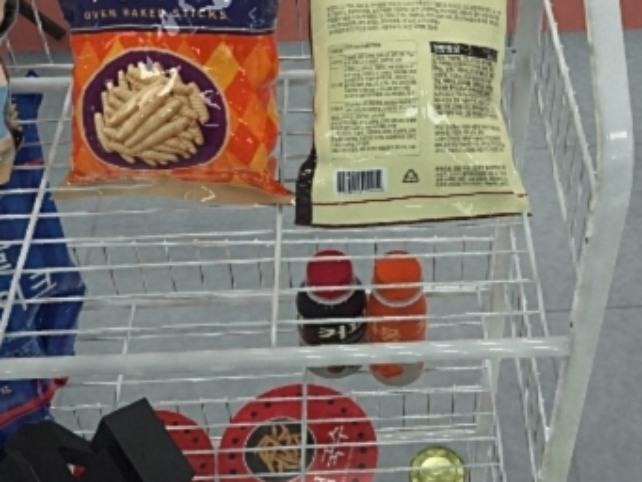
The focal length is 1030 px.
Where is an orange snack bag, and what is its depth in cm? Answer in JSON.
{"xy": [200, 136], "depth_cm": 65.3}
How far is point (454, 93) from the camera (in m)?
0.664
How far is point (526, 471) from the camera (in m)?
1.516
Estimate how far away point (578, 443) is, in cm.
155.1
